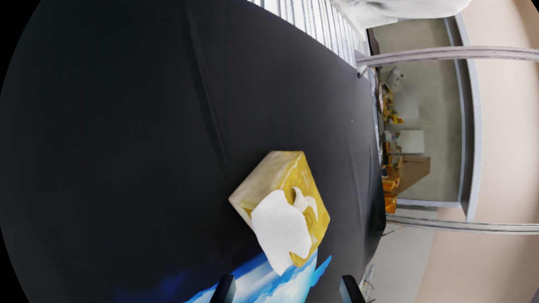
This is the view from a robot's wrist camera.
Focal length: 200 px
I need the approach-axis distance from the fingertips to the white sheet at pixel (272, 226). No need to be exact. Tell me briefly. 4 cm along the approach axis.
I need the approach-axis distance from the fingertips to the spot at (215, 284). No need to be exact. Tell me briefly. 5 cm along the approach axis.
I need the approach-axis distance from the fingertips to the spot at (344, 191). No need to be exact. Tell me briefly. 34 cm along the approach axis.
Please tell me the depth of the spot at (158, 184) as seen from the camera. No need to be exact. Tell me briefly. Around 15 cm.
how to center the jaws on the white sheet at pixel (272, 226)? left or right, up or down, how much
No need to be exact. Tell me briefly. Shift 1 cm left and 3 cm up.
State the up/down offset of the spot at (215, 284) from the gripper's pointing line in the gripper's own frame. No need to be exact. Tell me briefly. I'd say 5 cm down.
Give the horizontal offset in the image from the fingertips to the spot at (215, 284). No need to be exact. Tell me briefly. From here, 8 cm left.
